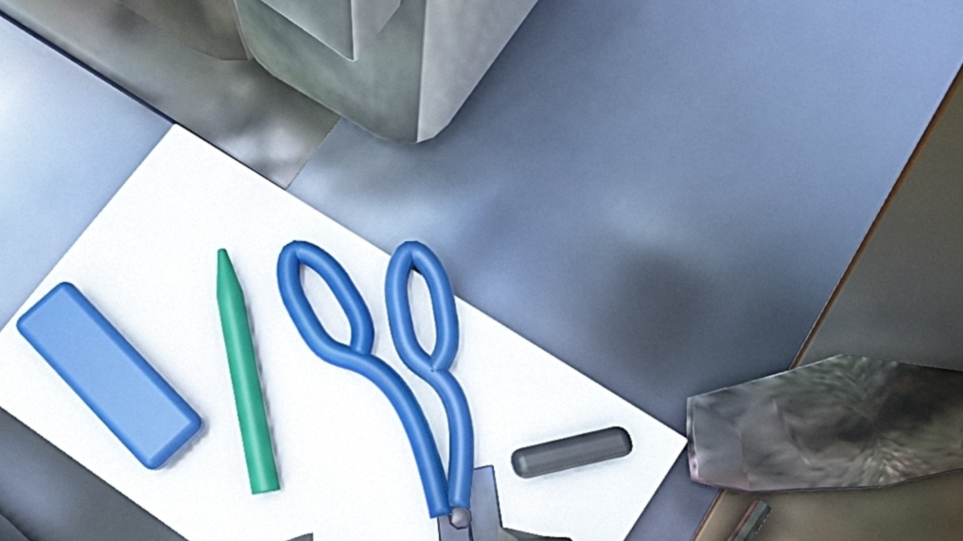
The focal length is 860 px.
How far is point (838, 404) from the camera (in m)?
0.266
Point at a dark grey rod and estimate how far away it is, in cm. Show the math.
Location: (558, 455)
Opposite edges: (511, 466), (630, 438)
Span in pixels = sqrt((630 - 511)^2 + (466 - 438)^2) = 122 px
Real span: about 3.7 cm
Distance from the camera = focal length * real span / span in pixels = 860 * 3.7 / 122 = 26.1 cm
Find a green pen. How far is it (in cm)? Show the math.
Location: (240, 366)
Opposite edges: (220, 247), (266, 493)
Span in pixels = sqrt((266 - 220)^2 + (493 - 247)^2) = 250 px
Real span: about 8.1 cm
Distance from the camera = focal length * real span / span in pixels = 860 * 8.1 / 250 = 27.9 cm
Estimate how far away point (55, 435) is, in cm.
27.4
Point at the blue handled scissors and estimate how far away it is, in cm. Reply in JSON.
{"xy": [466, 507], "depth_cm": 25.7}
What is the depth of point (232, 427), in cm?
27.2
